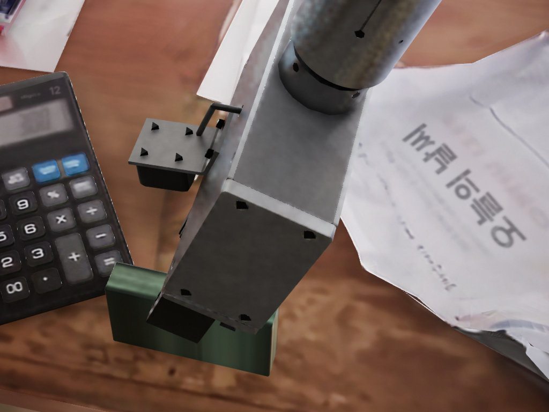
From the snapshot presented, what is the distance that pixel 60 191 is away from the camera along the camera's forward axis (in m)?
0.664

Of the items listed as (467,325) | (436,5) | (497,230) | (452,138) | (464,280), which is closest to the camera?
(436,5)

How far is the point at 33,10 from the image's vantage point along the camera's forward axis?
79.1 cm

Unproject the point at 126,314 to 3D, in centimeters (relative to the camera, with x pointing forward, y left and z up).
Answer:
(59.0, 8.2, -6.1)

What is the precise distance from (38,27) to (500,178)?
1.155 feet

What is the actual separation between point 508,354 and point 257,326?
0.191 meters

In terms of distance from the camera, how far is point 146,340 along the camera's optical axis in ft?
1.990

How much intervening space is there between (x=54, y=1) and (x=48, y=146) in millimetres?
163

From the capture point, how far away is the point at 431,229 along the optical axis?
0.654 metres

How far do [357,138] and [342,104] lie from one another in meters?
0.014

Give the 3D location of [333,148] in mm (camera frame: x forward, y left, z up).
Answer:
(400, -22, 22)

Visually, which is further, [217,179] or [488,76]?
[488,76]

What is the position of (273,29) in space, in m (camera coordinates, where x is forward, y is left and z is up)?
(0.450, 0.001, 0.075)

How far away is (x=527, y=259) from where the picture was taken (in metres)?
0.658

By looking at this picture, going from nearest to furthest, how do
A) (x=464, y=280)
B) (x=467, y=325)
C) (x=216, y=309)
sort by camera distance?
(x=216, y=309) < (x=467, y=325) < (x=464, y=280)

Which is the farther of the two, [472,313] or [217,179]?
[472,313]

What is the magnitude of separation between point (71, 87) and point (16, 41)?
0.093 m

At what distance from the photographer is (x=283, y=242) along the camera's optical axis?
387 mm

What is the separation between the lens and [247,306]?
42.5 cm

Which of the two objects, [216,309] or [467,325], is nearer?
[216,309]

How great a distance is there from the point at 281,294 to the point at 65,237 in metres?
0.268

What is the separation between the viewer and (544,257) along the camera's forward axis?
0.661 m

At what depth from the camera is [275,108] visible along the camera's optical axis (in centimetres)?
40.1
